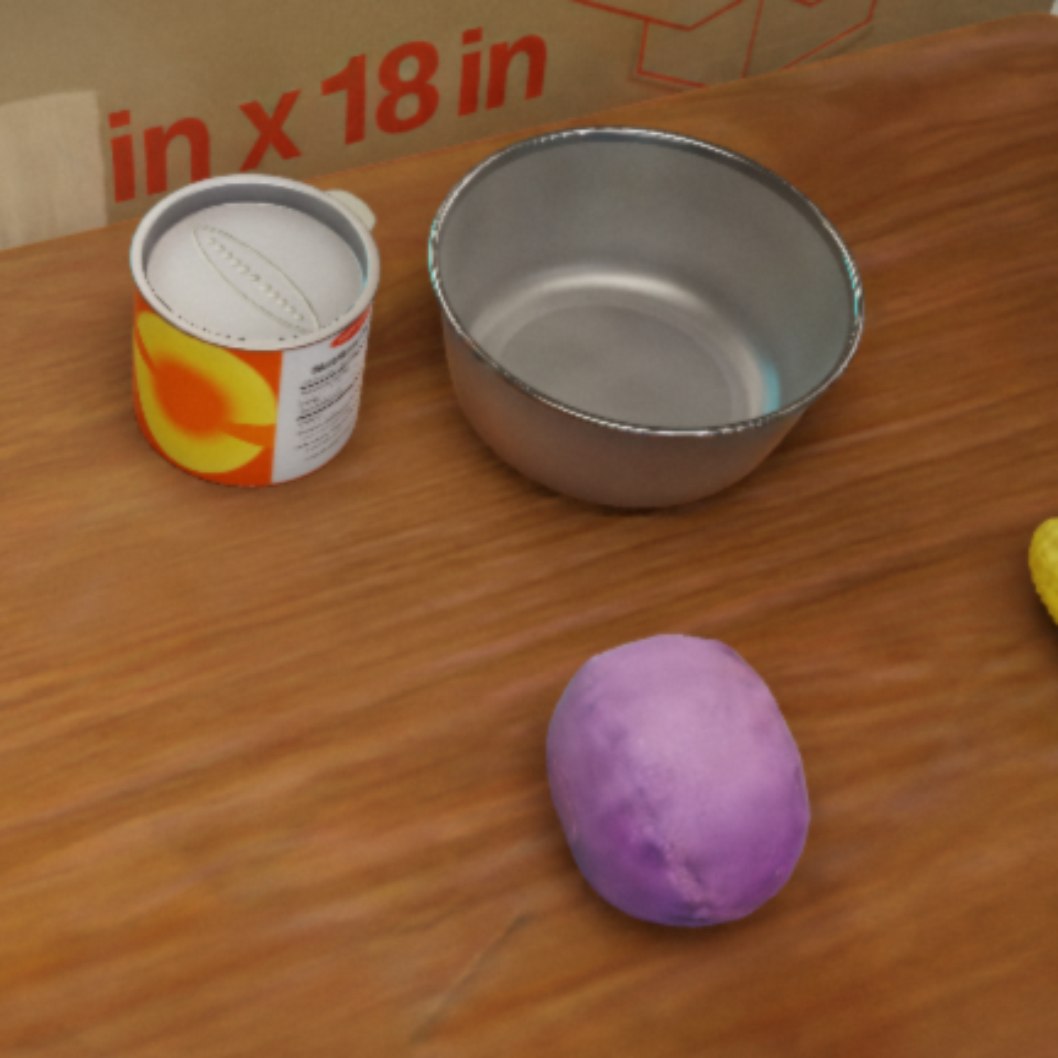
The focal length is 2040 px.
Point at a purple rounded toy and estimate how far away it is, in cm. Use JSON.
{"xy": [633, 804], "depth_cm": 45.2}
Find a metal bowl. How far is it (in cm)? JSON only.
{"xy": [603, 287], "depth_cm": 61.6}
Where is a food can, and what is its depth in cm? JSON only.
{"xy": [292, 405], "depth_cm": 53.7}
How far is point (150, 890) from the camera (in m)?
0.48
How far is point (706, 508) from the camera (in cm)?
56.9
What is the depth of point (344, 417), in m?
0.56
